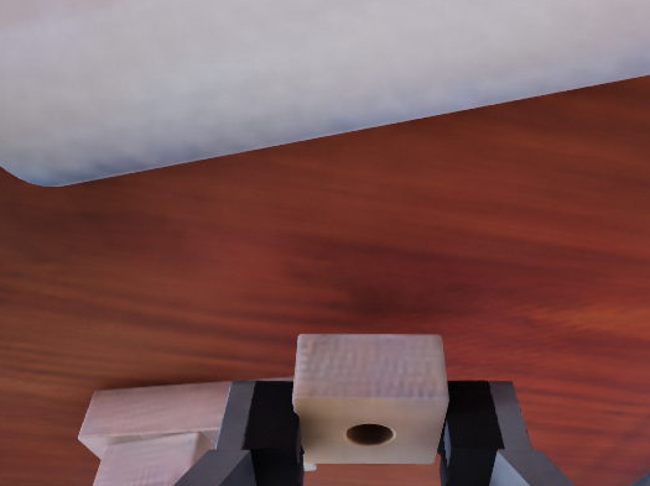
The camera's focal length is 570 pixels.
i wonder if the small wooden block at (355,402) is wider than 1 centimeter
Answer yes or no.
yes
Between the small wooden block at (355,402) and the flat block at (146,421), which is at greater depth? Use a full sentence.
Looking at the small wooden block at (355,402) and the flat block at (146,421), the one further back is the flat block.
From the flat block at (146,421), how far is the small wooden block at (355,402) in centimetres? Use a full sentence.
The distance of the flat block at (146,421) from the small wooden block at (355,402) is about 8.0 centimeters.
